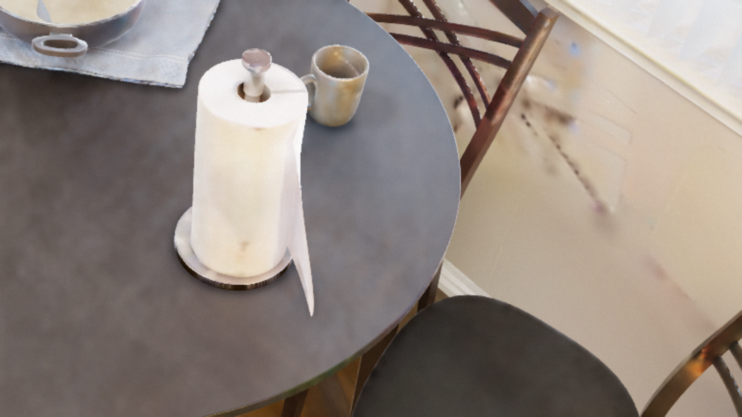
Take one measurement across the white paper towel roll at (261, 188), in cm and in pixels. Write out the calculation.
Physical span ≈ 13.7 cm
Opposite edges: (193, 190), (300, 187)
Span in the image = √((300 − 193)² + (190 − 187)²) = 107 px
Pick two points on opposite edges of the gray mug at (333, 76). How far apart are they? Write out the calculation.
Physical span ≈ 12.7 cm
Opposite edges: (319, 123), (343, 45)
Span in the image = √((343 − 319)² + (123 − 45)²) = 82 px
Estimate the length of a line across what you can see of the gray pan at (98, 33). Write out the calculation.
Physical span ≈ 18.8 cm
Opposite edges: (11, 35), (133, 26)
Span in the image = √((133 − 11)² + (35 − 26)²) = 122 px
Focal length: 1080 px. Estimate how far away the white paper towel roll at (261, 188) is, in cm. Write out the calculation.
Depth = focal length × physical span ÷ span in the image = 1080 × 13.7 ÷ 107 = 138.3 cm
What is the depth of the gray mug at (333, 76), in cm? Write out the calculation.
Depth = focal length × physical span ÷ span in the image = 1080 × 12.7 ÷ 82 = 167.3 cm
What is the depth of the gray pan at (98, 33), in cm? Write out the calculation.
Depth = focal length × physical span ÷ span in the image = 1080 × 18.8 ÷ 122 = 166.4 cm
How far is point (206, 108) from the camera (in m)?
1.263
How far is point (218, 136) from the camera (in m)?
1.274
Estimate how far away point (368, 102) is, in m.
1.771
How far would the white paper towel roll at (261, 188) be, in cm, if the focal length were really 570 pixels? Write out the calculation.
Depth = focal length × physical span ÷ span in the image = 570 × 13.7 ÷ 107 = 73.0 cm
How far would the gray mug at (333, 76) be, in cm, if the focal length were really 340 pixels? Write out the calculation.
Depth = focal length × physical span ÷ span in the image = 340 × 12.7 ÷ 82 = 52.7 cm
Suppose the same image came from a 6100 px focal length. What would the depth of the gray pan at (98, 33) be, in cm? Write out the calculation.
Depth = focal length × physical span ÷ span in the image = 6100 × 18.8 ÷ 122 = 940.0 cm
